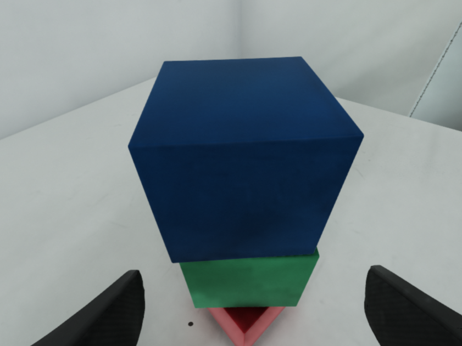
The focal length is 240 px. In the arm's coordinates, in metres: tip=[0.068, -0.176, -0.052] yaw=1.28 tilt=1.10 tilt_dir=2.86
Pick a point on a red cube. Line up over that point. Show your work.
Red cube: pixel (233, 324)
Going straight down, the gripper lands at: (250, 311)
Error right in the image ≈ -0.008 m
Error up in the image ≈ -0.004 m
Image right, in the arm's axes = (cos(yaw), sin(yaw)) = (cos(1.28), sin(1.28)) = (0.287, 0.958)
Image up, in the arm's axes = (-sin(yaw), cos(yaw)) = (-0.958, 0.287)
Move = error right × image right + error up × image up = -0.008 × (0.287, 0.958) + (-0.004) × (-0.958, 0.287) = (0.002, -0.009) m
Goal = tip + move = (0.068, -0.176) + (0.002, -0.009) = (0.070, -0.185) m
Distance to move = √(0.002² + (-0.009)²) = 0.009 m
Lined up already (within 0.02 m)? 0.009 < 0.02, so yes
